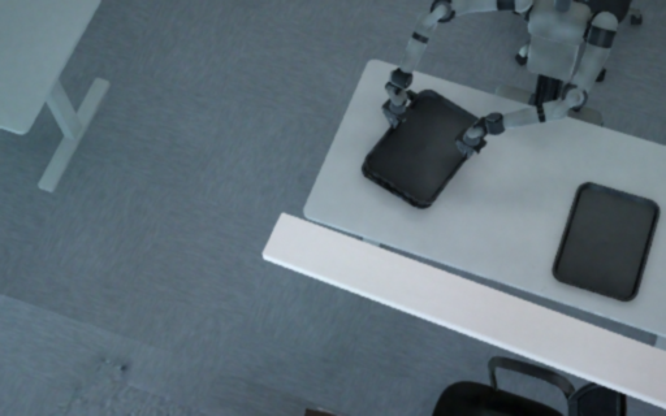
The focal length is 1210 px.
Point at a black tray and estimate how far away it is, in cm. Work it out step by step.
Location: (608, 224)
Opposite edges: (564, 229), (648, 254)
Span in the image = sqrt((648 - 564)^2 + (254 - 229)^2) = 88 px
Real span: about 30.6 cm
Depth = focal length * real span / span in the image = 1210 * 30.6 / 88 = 420.8 cm
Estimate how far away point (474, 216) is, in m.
4.419
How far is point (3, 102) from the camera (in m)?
4.747
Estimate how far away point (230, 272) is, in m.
5.173
